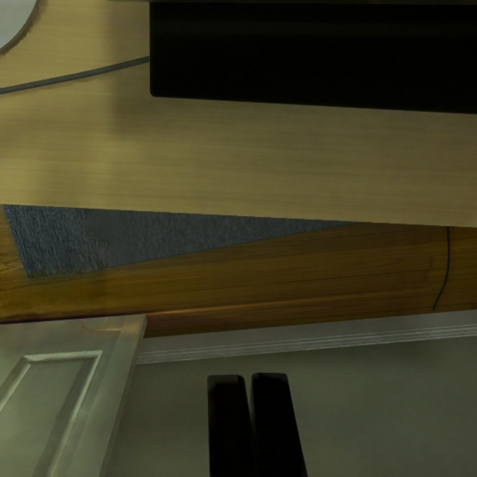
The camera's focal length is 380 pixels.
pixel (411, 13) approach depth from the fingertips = 21.3 cm
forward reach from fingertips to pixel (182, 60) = 21.3 cm
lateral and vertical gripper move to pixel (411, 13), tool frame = right by 11.9 cm, then up by 10.7 cm
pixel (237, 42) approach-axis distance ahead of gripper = 21.3 cm
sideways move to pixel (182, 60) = left by 2.6 cm
